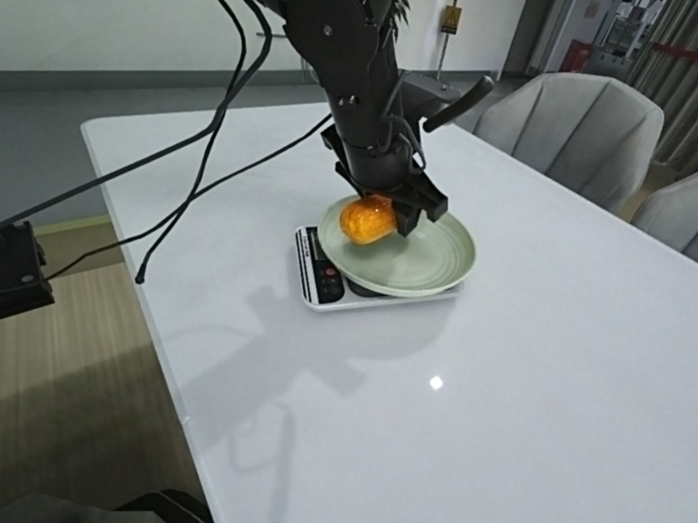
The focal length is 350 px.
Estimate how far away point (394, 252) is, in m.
0.43
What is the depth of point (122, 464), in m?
0.88
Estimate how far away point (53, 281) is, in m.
1.23
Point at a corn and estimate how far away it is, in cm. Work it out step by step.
Position in the image: (381, 219)
Opposite edges: (361, 199), (374, 239)
Size in the image = sqrt((374 - 361)^2 + (239 - 199)^2) = 42 px
True size ≈ 4.5 cm
Depth = focal length * true size / size in the image = 350 * 4.5 / 42 = 37.5 cm
